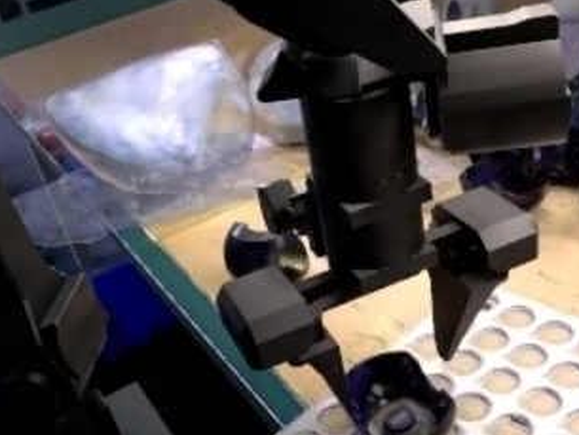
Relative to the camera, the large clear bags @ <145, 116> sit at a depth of 941mm.
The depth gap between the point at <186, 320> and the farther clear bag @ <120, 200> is 176mm.
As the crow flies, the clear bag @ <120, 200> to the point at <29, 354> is 454mm.
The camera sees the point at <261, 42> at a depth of 1424mm.
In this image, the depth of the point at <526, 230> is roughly 445mm.
